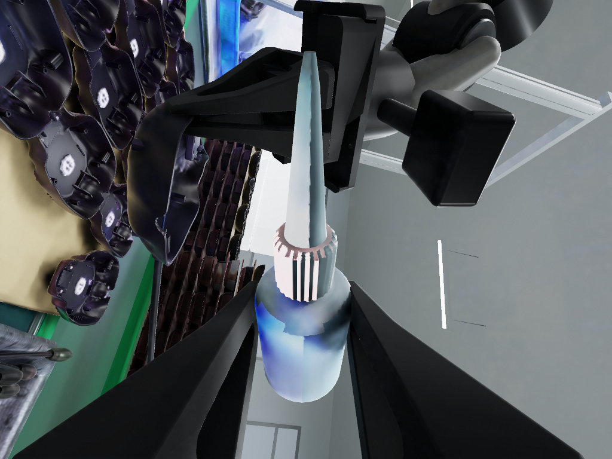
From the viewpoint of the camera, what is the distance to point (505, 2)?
0.201 meters

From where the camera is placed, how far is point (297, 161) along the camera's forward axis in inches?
2.65

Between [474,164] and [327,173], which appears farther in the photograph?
[327,173]

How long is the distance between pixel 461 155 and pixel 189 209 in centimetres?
18.6

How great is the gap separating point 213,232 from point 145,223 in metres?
0.819

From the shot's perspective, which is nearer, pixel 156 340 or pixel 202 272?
pixel 156 340

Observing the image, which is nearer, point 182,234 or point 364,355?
point 364,355

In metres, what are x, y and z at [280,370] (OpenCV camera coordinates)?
(-0.009, 0.049, 0.106)

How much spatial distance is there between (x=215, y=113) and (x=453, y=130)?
0.106 meters

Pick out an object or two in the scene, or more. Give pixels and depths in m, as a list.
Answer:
- glue bottle (312, 331): 0.089 m
- black plastic shell (78, 274): 0.379 m

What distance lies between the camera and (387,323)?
77 mm

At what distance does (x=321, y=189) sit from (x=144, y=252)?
0.769m

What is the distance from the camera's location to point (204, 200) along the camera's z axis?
0.969 meters

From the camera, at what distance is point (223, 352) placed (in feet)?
0.223

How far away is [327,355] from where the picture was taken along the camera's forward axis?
100 mm

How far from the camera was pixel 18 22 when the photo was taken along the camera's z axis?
226 millimetres

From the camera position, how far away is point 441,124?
0.126 meters

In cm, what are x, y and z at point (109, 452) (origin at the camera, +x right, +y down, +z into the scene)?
(-2.6, 3.0, 4.0)
